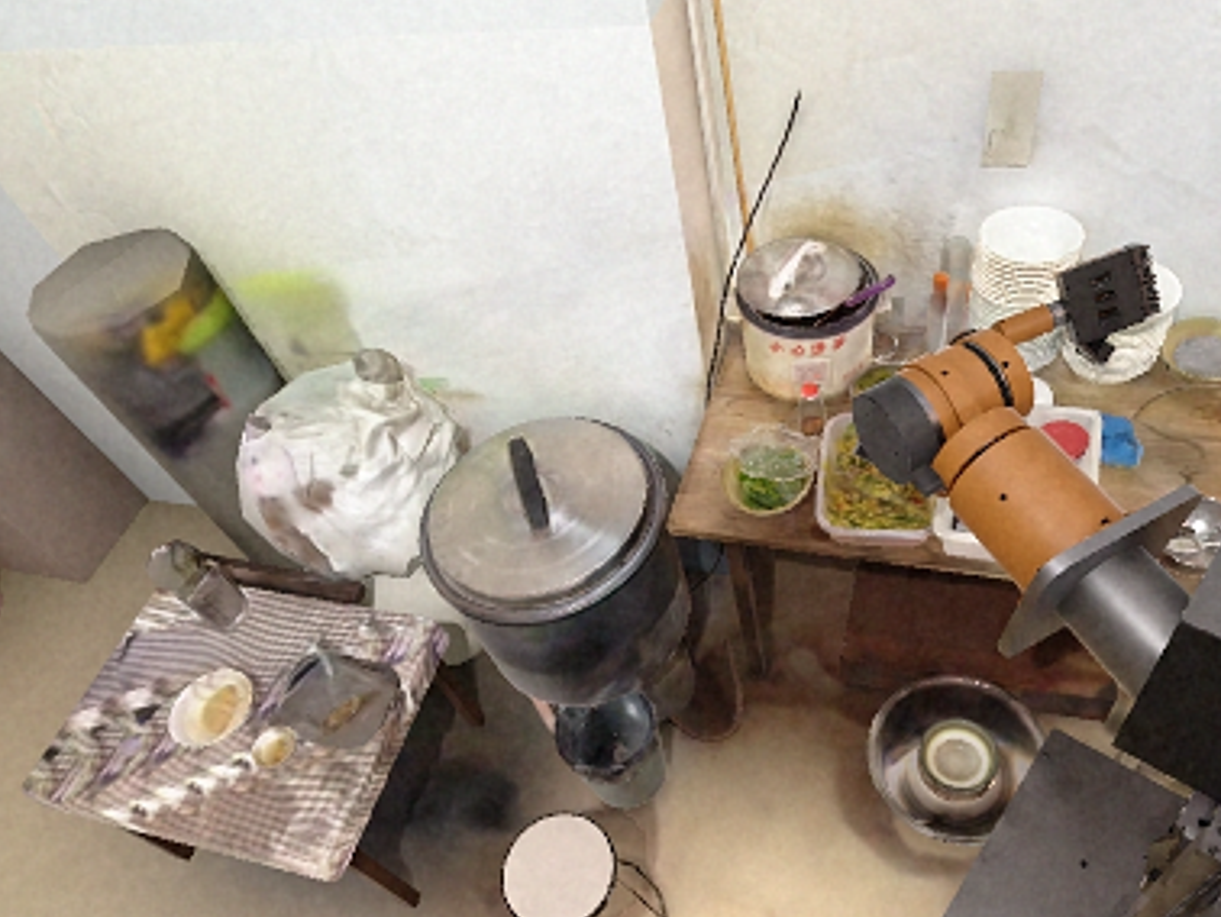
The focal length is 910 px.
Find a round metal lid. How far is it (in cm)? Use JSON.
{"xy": [508, 489], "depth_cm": 183.4}
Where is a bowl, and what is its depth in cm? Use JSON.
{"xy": [973, 737], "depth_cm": 206.0}
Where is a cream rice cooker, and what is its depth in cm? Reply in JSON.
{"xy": [802, 353], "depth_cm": 173.7}
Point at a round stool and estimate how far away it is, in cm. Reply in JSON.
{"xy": [560, 860], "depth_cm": 170.6}
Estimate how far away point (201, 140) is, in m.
1.74
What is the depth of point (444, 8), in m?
1.40
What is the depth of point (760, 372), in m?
1.84
